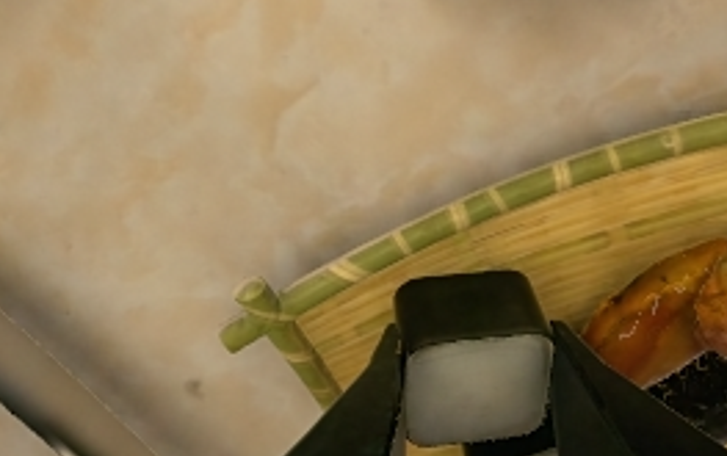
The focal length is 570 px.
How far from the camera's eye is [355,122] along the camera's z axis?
0.16 m

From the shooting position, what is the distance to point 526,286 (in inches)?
6.37

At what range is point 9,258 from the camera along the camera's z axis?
0.641ft

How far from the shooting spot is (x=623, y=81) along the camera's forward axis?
0.15 m

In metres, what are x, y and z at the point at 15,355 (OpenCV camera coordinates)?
(-0.102, 0.034, 0.191)

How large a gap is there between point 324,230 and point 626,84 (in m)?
0.10

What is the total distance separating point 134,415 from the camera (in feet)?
0.74

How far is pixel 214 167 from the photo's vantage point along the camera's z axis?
0.568 ft

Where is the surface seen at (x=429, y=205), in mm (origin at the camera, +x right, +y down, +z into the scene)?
(22, -9, 174)

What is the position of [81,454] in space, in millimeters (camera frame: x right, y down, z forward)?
(-83, 65, 197)

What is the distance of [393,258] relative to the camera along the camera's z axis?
15.8cm

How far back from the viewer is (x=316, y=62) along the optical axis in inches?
6.06

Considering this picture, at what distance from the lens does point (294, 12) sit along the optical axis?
0.484ft
